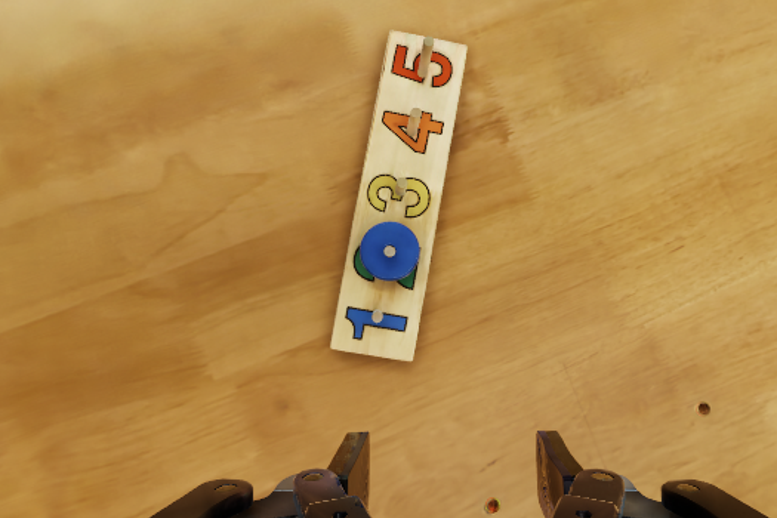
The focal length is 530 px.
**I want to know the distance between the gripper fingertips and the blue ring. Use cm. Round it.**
17

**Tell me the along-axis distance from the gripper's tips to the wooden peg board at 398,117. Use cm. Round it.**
17

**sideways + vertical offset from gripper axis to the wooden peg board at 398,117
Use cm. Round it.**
left: 3, up: 16

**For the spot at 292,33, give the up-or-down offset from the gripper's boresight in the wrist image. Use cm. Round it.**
up: 22

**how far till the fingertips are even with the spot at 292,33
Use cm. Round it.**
17

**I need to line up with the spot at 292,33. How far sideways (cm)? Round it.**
left: 11

